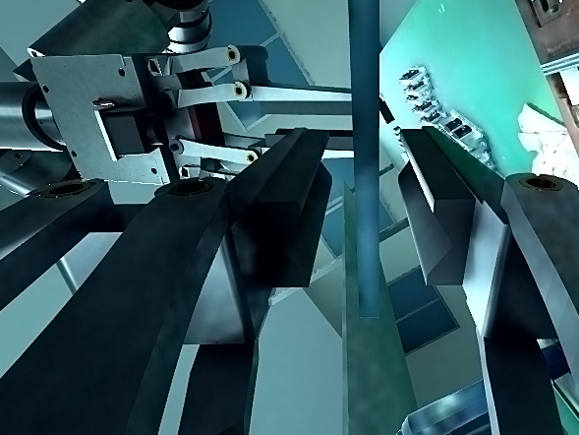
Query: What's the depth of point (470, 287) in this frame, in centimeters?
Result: roughly 5.6 cm
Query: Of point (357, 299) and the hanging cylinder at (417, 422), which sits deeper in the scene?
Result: point (357, 299)
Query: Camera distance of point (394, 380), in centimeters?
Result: roughly 117.7 cm
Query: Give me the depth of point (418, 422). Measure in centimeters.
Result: roughly 37.6 cm
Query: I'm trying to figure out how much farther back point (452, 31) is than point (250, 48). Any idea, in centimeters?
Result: roughly 13.6 cm
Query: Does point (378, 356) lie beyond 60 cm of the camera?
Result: yes
